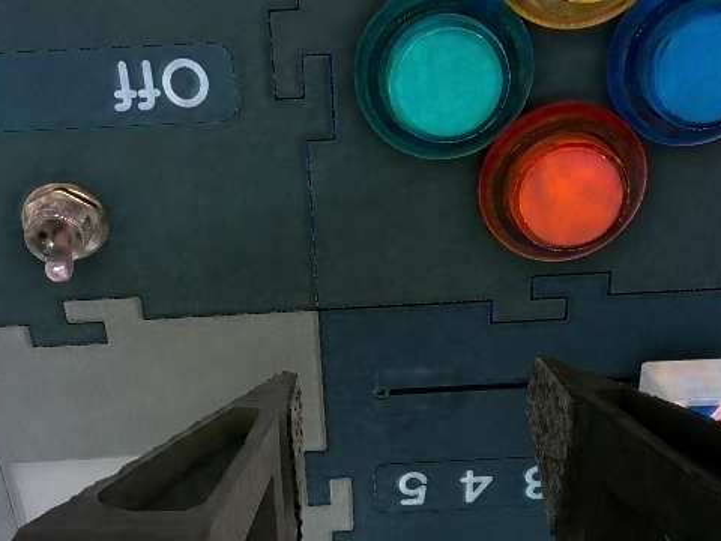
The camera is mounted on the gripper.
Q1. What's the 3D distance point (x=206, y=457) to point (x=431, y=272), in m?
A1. 0.080 m

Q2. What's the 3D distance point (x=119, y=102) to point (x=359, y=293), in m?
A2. 0.062 m

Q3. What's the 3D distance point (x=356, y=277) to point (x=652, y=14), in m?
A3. 0.076 m

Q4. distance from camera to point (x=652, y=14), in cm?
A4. 15.8 cm

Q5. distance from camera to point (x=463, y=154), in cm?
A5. 16.9 cm

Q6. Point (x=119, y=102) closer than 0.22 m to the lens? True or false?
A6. True

